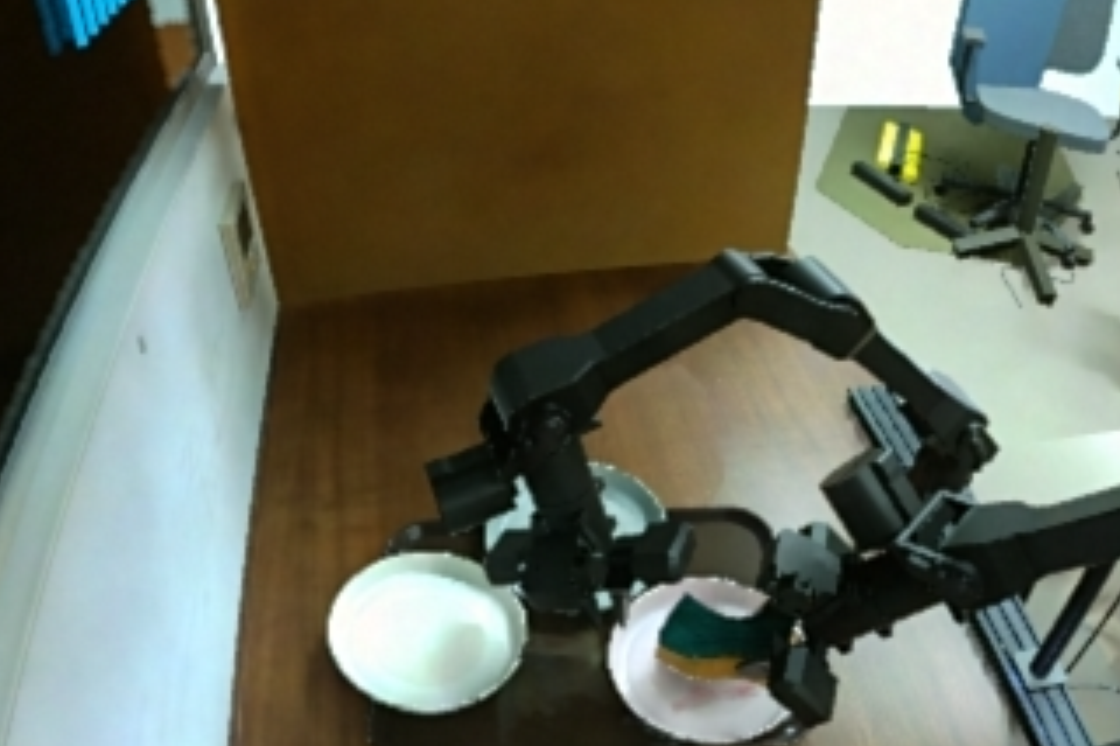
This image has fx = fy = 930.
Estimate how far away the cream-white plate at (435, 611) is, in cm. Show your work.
Actual span ≈ 18.6 cm
Edge pixels: (329, 632), (525, 632)
Apparent span = 525 − 329 = 196 px
Distance from the camera = focal length × actual span ÷ apparent span = 930 × 18.6 ÷ 196 = 88.3 cm
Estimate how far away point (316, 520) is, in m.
1.02
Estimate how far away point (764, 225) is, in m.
1.34
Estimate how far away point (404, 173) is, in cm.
121.7
